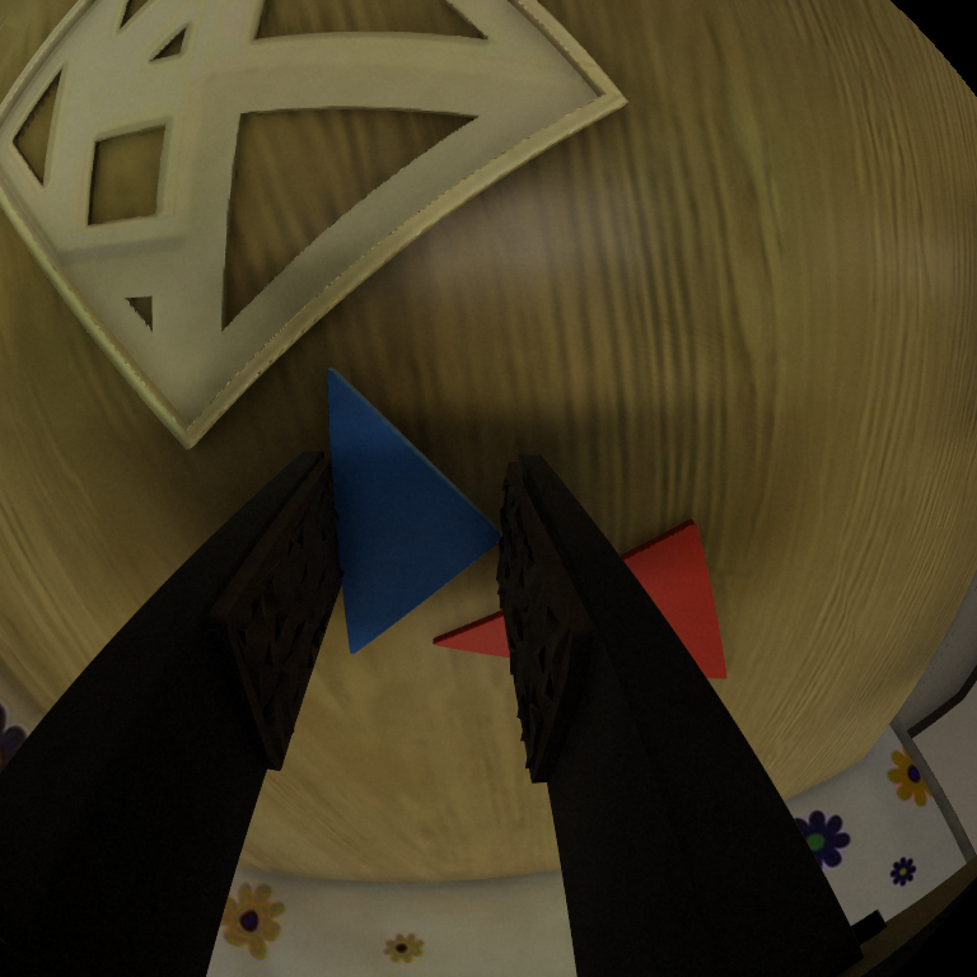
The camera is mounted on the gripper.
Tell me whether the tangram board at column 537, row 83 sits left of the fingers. No.
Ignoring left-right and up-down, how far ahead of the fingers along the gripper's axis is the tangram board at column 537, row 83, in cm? 2.0 cm.
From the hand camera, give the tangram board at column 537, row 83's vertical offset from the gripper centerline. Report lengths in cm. Up 8.9 cm.
